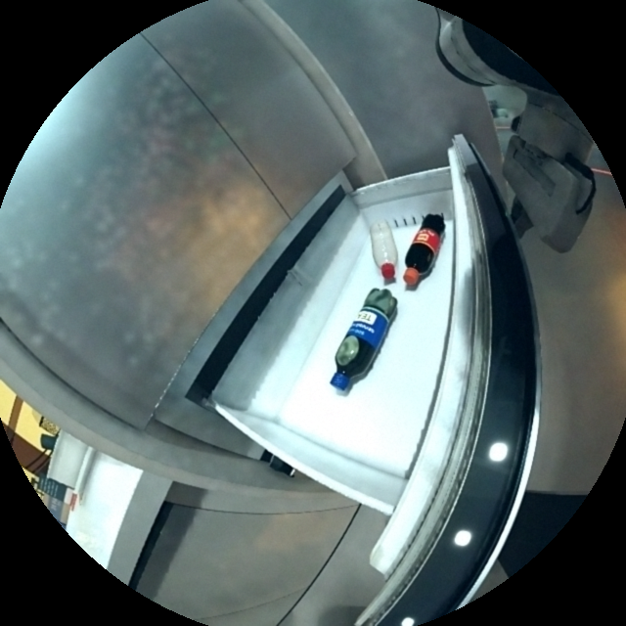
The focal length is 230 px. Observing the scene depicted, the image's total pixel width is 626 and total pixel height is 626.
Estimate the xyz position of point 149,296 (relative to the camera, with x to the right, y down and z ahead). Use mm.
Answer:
(-192, -19, 218)

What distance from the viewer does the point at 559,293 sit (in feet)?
2.10

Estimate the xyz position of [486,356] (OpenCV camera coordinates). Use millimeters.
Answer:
(103, 26, 106)

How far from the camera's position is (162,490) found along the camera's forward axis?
0.16 metres

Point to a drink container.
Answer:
(371,317)

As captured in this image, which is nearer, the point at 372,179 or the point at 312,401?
the point at 312,401

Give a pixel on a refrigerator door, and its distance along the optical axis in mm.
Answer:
(316, 149), 429 mm

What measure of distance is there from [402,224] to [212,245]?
55.8 cm

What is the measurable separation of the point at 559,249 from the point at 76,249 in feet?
1.59

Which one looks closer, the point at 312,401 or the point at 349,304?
the point at 312,401

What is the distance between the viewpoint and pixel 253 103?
0.29 m

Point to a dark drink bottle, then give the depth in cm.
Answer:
[420, 255], 42.3 cm

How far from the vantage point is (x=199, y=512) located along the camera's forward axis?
0.671ft

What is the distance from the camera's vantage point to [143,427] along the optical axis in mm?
203

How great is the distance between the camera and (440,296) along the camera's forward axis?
0.40 m

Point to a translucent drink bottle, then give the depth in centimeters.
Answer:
(384, 232), 54.9 centimeters

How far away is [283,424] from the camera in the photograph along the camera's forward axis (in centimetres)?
40.8

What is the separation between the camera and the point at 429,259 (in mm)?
426

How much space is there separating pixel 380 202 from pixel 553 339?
943 millimetres

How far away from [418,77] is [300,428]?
882 mm
